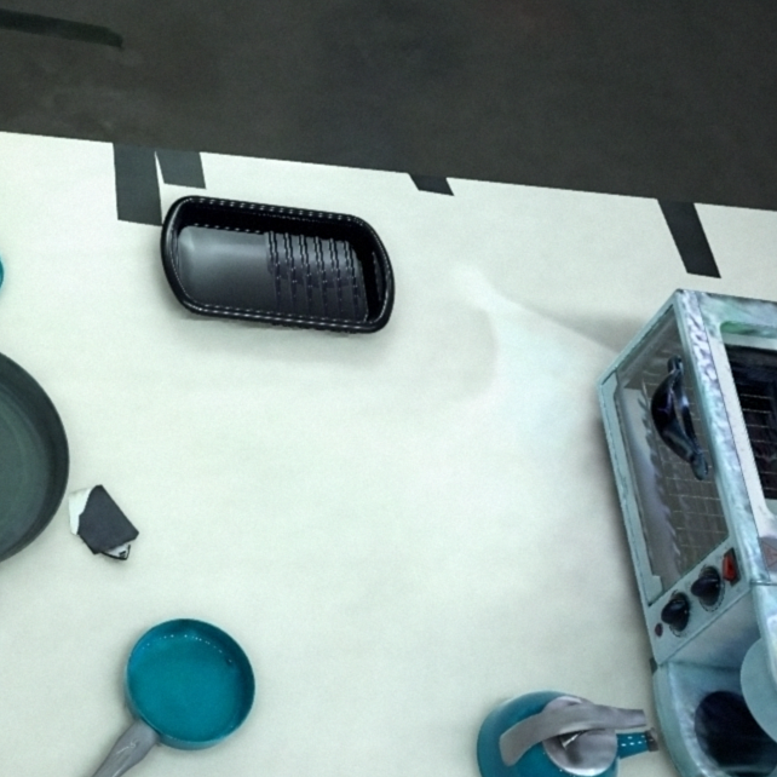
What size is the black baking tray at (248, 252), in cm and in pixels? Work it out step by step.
Physical span ≈ 25.2 cm
Edge pixels: (159, 250), (394, 279)
Apparent span = √((394 - 159)² + (279 - 250)²) = 237 px
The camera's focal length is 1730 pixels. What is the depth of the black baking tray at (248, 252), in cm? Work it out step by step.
Depth = focal length × physical span / apparent span = 1730 × 25.2 / 237 = 183.9 cm
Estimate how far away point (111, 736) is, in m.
1.47
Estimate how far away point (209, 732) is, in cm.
149.0
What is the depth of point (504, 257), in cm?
190.4
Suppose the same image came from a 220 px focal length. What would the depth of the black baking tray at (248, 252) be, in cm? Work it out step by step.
Depth = focal length × physical span / apparent span = 220 × 25.2 / 237 = 23.4 cm
